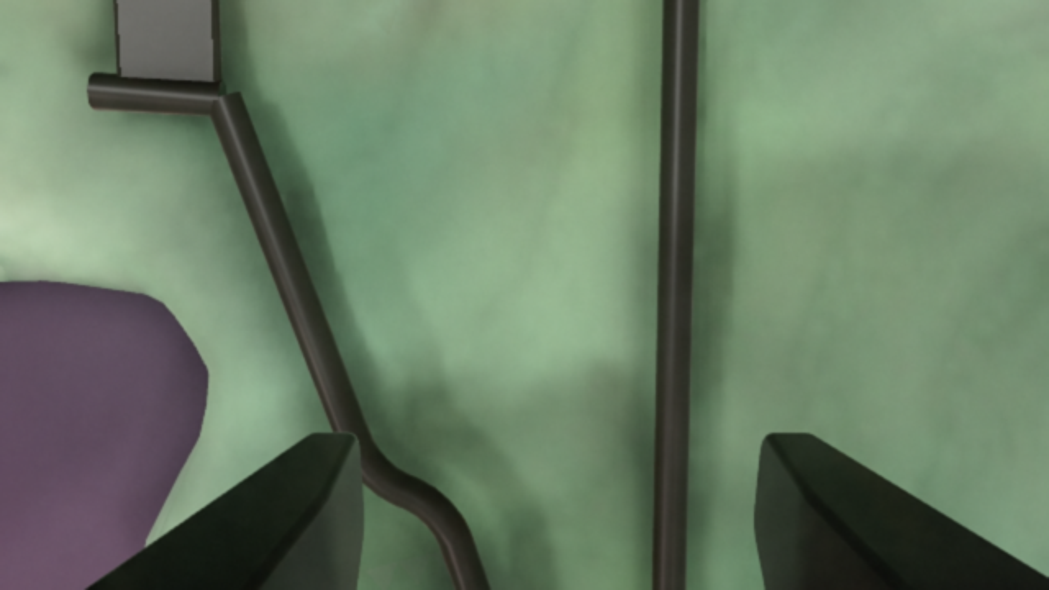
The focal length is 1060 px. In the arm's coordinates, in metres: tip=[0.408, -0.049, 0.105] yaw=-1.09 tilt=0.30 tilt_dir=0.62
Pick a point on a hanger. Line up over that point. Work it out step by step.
Hanger: at (148, 77)
Where the gripper would land: (564, 338)
Gap right in the picture ≈ -0.069 m
Gap up in the picture ≈ 0.045 m
Picture right, in the arm's axes = (cos(yaw), sin(yaw)) = (cos(-1.09), sin(-1.09)) = (0.462, -0.887)
Picture up, in the arm's axes = (-sin(yaw), cos(yaw)) = (0.887, 0.462)
Move = gap right × picture right + gap up × picture up = -0.069 × (0.462, -0.887) + 0.045 × (0.887, 0.462) = (0.008, 0.082) m
Target = tip + move = (0.408, -0.049) + (0.008, 0.082) = (0.416, 0.033) m
Distance to move = √(0.008² + 0.082²) = 0.082 m
Lined up before the move (within 0.02 m)? 0.082 ≥ 0.02, so no
